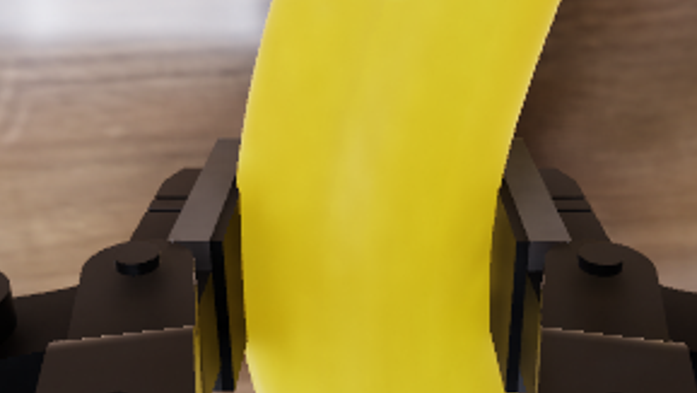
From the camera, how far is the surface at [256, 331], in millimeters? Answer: 116 millimeters
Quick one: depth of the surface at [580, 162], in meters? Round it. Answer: 0.15 meters
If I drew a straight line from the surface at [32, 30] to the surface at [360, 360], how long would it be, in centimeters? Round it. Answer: 8 centimeters
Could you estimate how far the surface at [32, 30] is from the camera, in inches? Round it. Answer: 5 inches
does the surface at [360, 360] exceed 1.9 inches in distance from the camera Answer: yes
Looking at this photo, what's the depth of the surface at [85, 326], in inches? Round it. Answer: 3 inches
